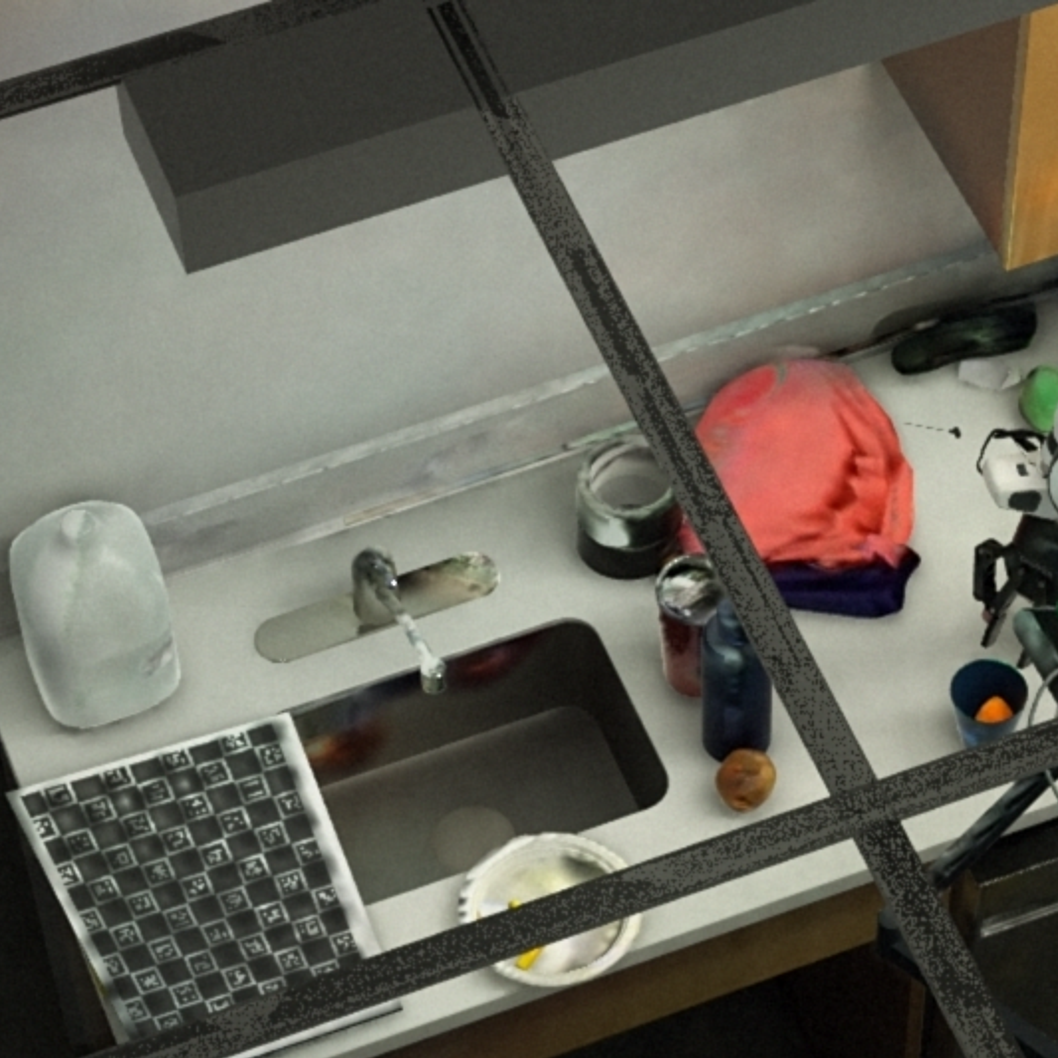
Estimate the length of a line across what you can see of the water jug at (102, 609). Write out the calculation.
True span ≈ 15.5 cm
Edges: (22, 630), (166, 594)
Apparent span = √((166 - 22)² + (630 - 594)²) = 148 px
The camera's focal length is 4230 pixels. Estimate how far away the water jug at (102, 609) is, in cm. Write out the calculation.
Depth = focal length × true span / apparent span = 4230 × 15.5 / 148 = 443.0 cm
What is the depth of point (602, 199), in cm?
429.0
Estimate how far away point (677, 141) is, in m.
4.266
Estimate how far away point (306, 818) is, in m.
4.286
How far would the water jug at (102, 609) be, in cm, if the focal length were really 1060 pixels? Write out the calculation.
Depth = focal length × true span / apparent span = 1060 × 15.5 / 148 = 111.0 cm
